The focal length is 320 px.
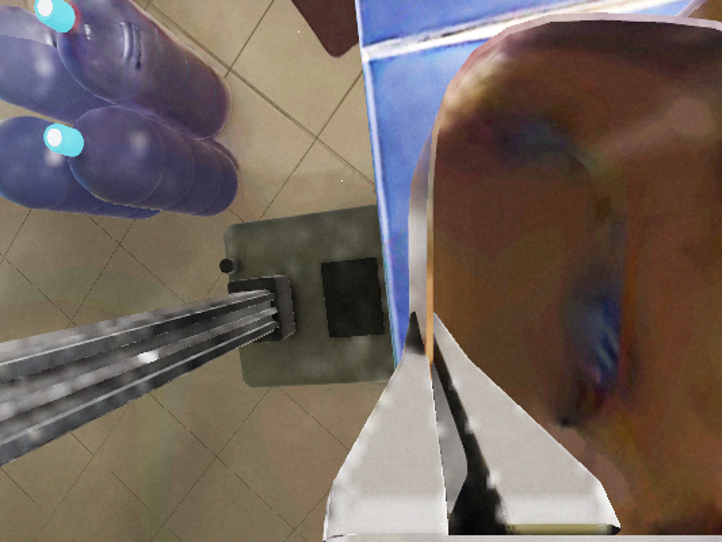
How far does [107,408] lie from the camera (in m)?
0.391

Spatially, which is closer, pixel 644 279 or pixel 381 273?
pixel 644 279

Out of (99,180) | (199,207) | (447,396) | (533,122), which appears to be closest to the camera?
(447,396)

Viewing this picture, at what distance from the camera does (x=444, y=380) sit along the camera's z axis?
89mm

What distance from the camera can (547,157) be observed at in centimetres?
16.1

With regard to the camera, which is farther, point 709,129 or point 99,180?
point 99,180

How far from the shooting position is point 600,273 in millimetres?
160

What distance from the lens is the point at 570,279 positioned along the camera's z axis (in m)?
0.166

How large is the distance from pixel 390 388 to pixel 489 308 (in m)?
0.110

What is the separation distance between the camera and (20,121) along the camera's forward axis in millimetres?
830

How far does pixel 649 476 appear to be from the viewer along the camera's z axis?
0.429 feet

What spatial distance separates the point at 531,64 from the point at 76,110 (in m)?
1.234

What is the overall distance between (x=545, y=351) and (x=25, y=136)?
1.150 m

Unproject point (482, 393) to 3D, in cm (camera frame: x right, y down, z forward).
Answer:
(3.0, 3.0, 7.5)

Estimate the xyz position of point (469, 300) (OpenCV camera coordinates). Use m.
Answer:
(0.060, 0.016, 0.169)

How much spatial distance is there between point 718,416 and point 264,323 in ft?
2.426

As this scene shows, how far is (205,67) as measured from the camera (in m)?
0.967
